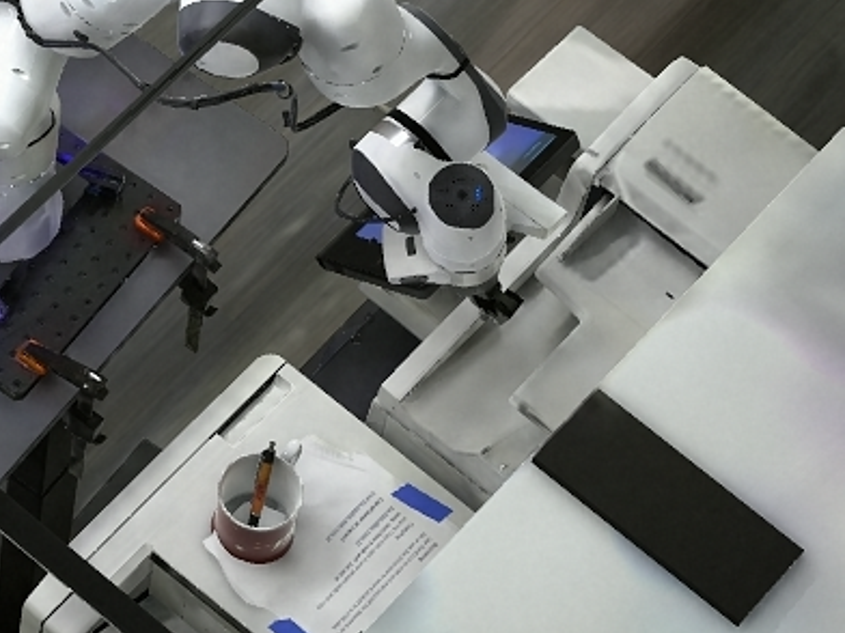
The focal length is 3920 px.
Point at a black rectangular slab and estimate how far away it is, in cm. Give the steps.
Pixel: (755, 558)
Edges: (565, 424), (771, 589)
Size in pixels = sqrt((771 - 565)**2 + (589 - 424)**2) = 264 px
Physical size ~ 23.0 cm
Depth = focal length * physical size / size in pixels = 3920 * 23.0 / 264 = 341.5 cm
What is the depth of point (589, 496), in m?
3.406
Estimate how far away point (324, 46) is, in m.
3.818
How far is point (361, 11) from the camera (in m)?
3.796
